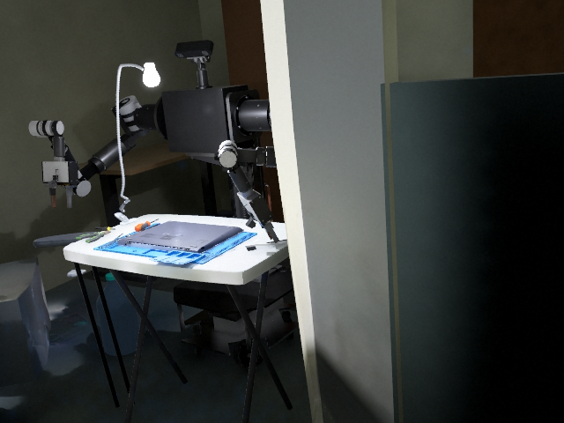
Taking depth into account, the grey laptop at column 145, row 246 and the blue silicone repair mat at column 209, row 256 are 0.27 m apart.
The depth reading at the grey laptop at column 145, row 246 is 1.93 m.
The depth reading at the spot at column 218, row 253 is 1.82 m.
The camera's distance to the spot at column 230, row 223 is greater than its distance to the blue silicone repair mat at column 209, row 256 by 0.36 m.
